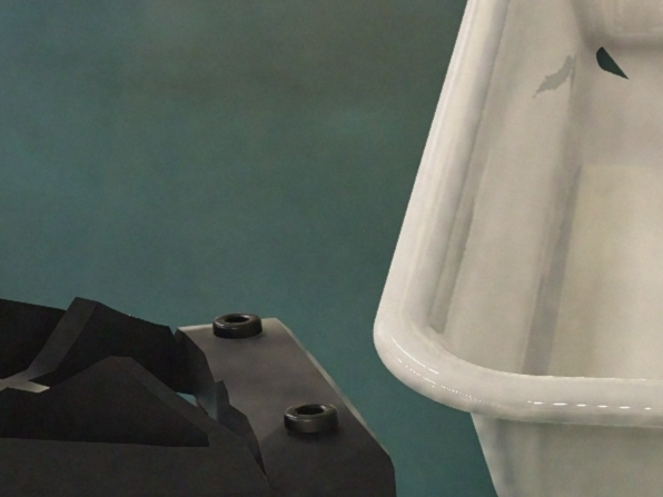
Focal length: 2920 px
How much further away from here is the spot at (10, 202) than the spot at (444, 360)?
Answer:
roughly 0.175 m
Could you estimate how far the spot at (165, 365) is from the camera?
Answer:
roughly 0.287 m
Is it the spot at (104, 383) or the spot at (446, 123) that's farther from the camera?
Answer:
the spot at (446, 123)
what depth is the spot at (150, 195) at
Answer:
roughly 0.684 m
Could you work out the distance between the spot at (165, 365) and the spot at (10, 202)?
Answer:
roughly 0.401 m
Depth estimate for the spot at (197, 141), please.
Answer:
roughly 0.712 m
